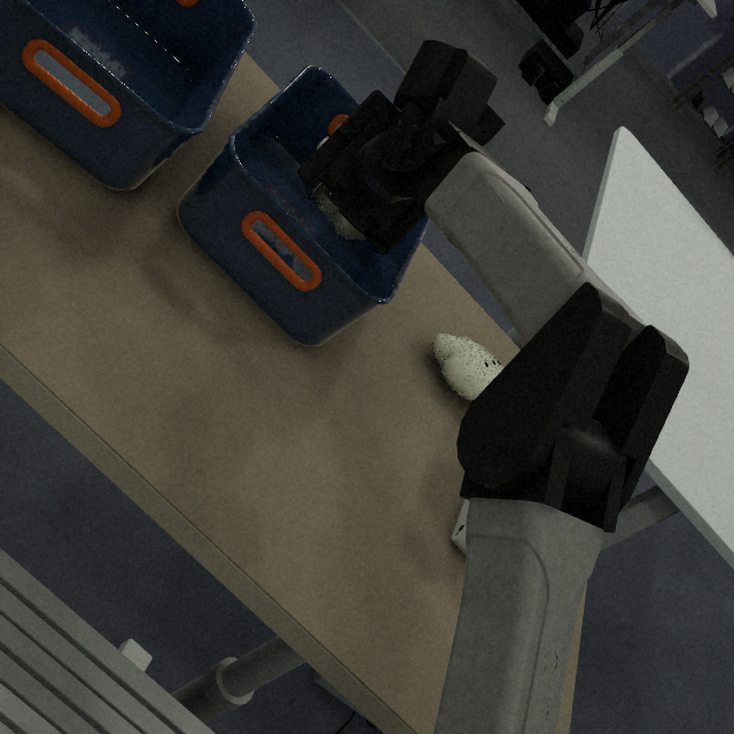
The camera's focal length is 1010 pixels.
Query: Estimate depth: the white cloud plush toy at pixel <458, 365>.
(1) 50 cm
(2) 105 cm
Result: (2) 105 cm
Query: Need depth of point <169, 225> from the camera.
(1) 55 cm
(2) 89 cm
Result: (2) 89 cm
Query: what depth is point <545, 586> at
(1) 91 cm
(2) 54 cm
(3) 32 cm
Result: (2) 54 cm
